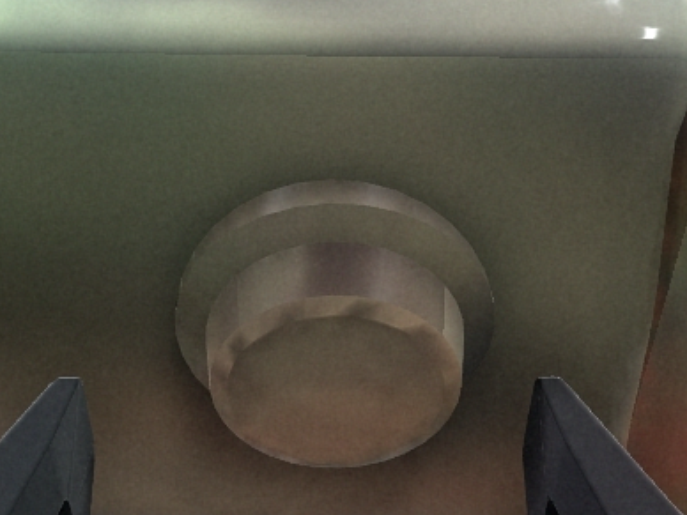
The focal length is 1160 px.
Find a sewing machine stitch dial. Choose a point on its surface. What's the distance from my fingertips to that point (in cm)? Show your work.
Where the fingertips would meet: pixel (309, 410), depth ≈ 14.4 cm
Sewing machine stitch dial: pixel (324, 310), depth ≈ 12.8 cm
Ahead = object depth − fingertip depth = 12.8 − 14.4 = -1.6 cm
Right of the fingertips ≈ 0.2 cm
Down from the fingertips ≈ -1.2 cm
Straight-line distance = √(ahead² + right² + down²) = √((-1.6)² + 0.2² + (-1.2)²) = 2.0 cm
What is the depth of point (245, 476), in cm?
16.5
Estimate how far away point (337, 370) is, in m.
0.134
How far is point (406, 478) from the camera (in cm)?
16.4
